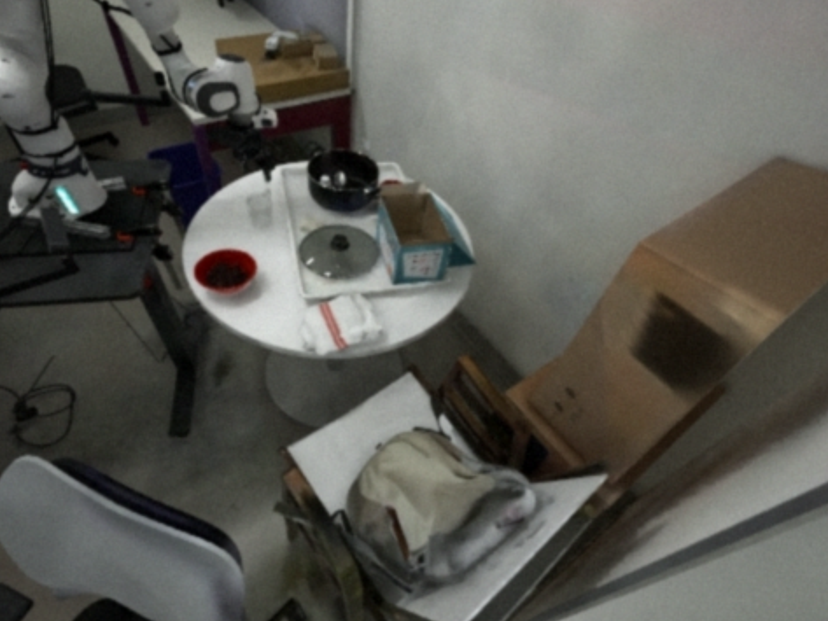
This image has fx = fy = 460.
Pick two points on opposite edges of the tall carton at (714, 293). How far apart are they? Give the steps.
Physical size ~ 22.1 cm
Endpoints: (656, 231), (761, 342)
Size in pixels = sqrt((761 - 656)**2 + (342 - 231)**2) = 153 px
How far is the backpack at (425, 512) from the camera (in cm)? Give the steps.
Physical size ~ 31.9 cm
Endpoints: (374, 570), (474, 458)
Size in pixels = sqrt((474 - 374)**2 + (570 - 458)**2) = 150 px
Distance = focal length * physical size / size in pixels = 460 * 31.9 / 150 = 97.8 cm
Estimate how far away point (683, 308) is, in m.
0.71
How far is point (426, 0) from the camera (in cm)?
163.1
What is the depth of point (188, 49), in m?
2.27
